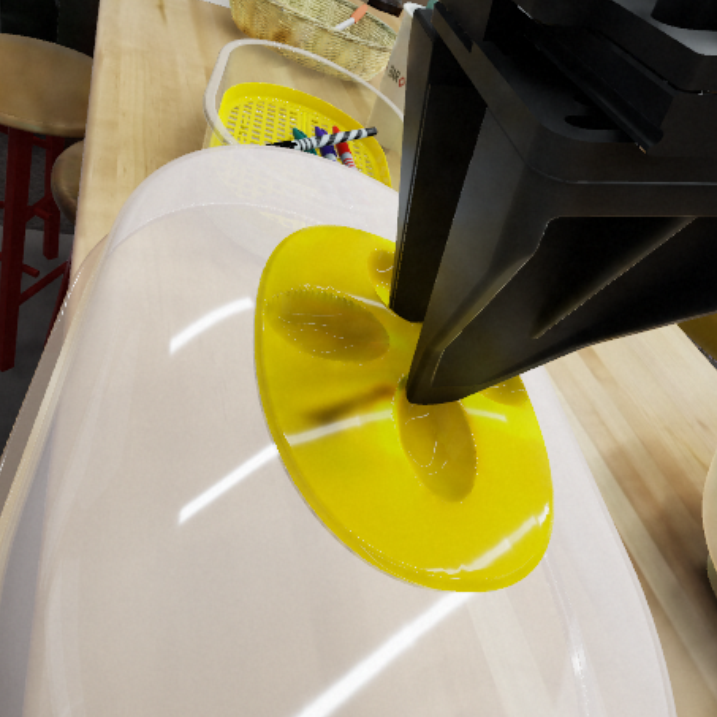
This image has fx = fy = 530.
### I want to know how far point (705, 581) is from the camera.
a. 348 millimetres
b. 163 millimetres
a

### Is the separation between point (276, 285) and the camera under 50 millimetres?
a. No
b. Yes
a

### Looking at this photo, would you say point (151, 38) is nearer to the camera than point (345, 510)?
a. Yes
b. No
b

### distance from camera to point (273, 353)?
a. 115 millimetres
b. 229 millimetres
a

